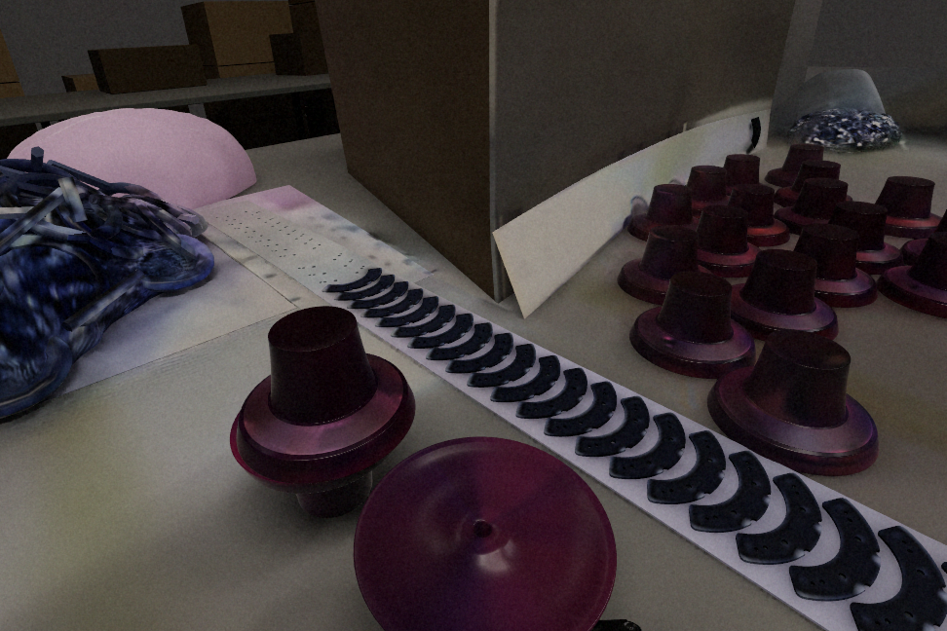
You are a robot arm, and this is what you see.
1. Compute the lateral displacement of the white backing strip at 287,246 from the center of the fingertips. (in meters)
0.177 m to the left, approximately.
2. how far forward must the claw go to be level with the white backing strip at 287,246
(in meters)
About 0.372 m along the axis.
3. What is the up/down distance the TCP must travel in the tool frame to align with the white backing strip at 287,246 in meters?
Should be 0.091 m up.
